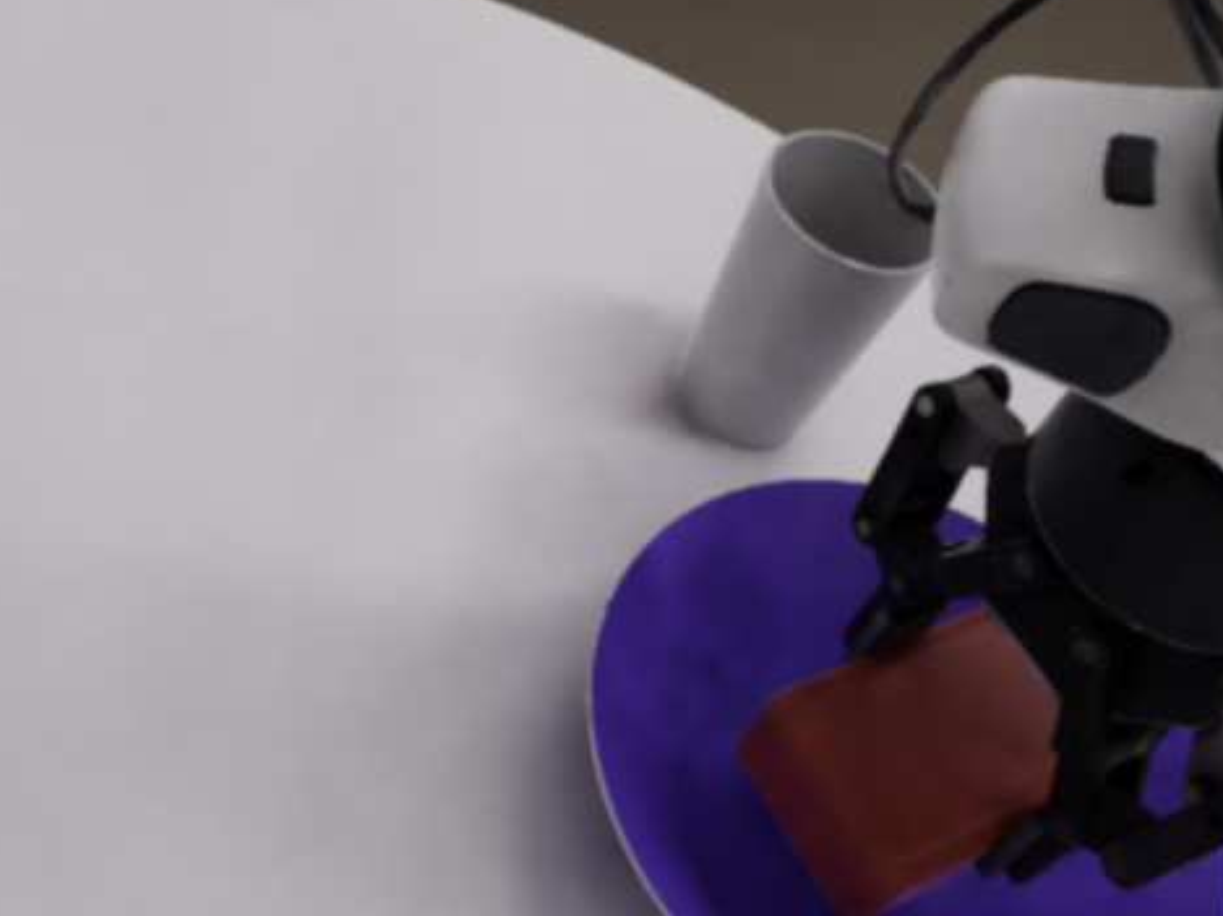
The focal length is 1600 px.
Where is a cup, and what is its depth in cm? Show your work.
Pixel: (739, 369)
Edge pixels: (746, 451), (877, 146)
Size in the image = sqrt((877 - 746)^2 + (451 - 146)^2) = 332 px
Physical size ≈ 11.4 cm
Distance = focal length * physical size / size in the image = 1600 * 11.4 / 332 = 54.9 cm
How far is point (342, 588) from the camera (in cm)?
51.0
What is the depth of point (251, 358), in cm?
55.4
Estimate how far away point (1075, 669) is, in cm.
39.4
